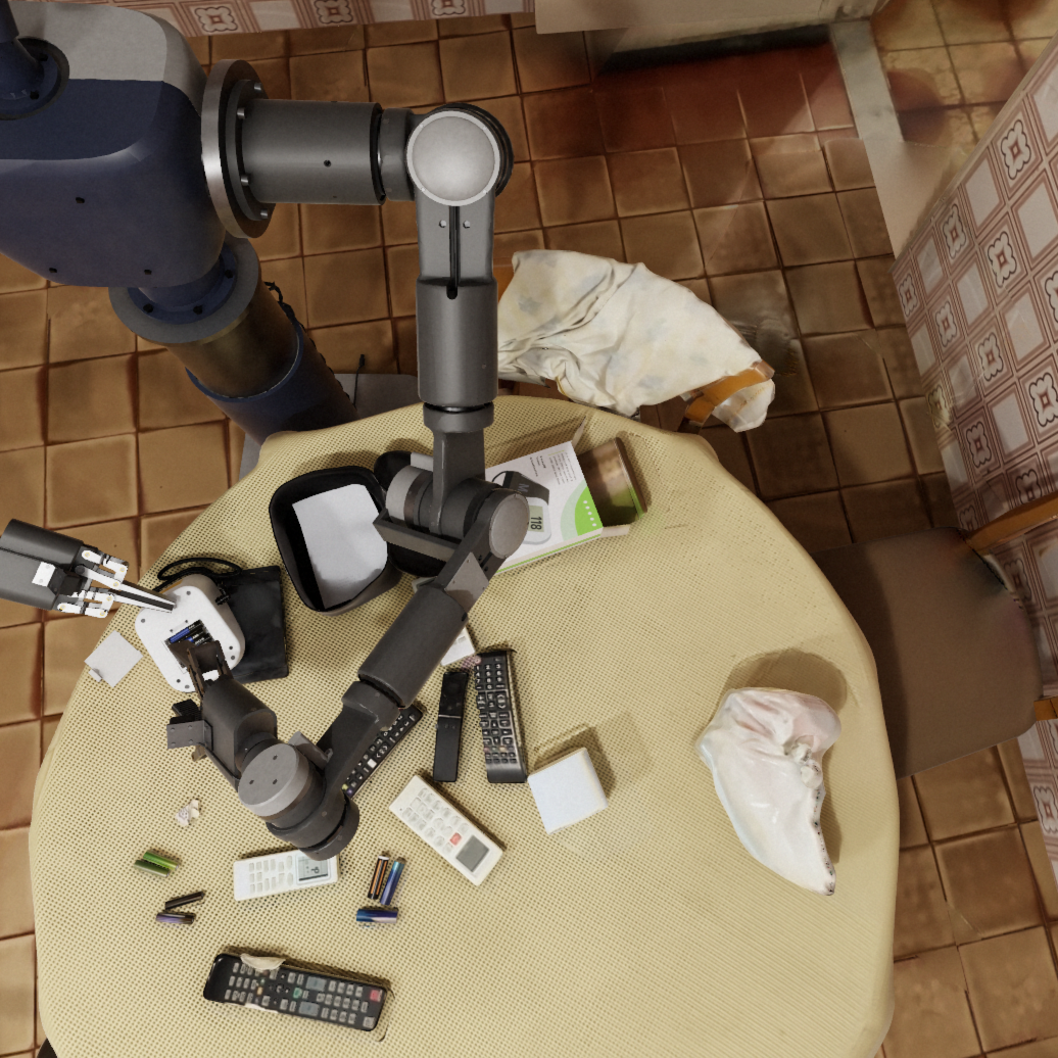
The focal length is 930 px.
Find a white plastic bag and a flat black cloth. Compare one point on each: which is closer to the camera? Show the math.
White plastic bag: pixel (775, 825), depth ≈ 112.1 cm
Flat black cloth: pixel (251, 591), depth ≈ 126.4 cm
Depths: 112.1 < 126.4
Closer to the camera: white plastic bag
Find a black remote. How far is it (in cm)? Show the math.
Pixel: (489, 674)
Edges: (488, 651), (508, 783)
Apparent span = √((508 − 488)² + (783 − 651)²) = 134 px
True span ≈ 16.8 cm
Depth = focal length × true span / apparent span = 930 × 16.8 / 134 = 116.6 cm
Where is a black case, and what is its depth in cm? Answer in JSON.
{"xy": [289, 544], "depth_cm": 128.7}
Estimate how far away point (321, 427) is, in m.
1.623
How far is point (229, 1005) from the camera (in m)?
1.117
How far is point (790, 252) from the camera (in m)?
2.441
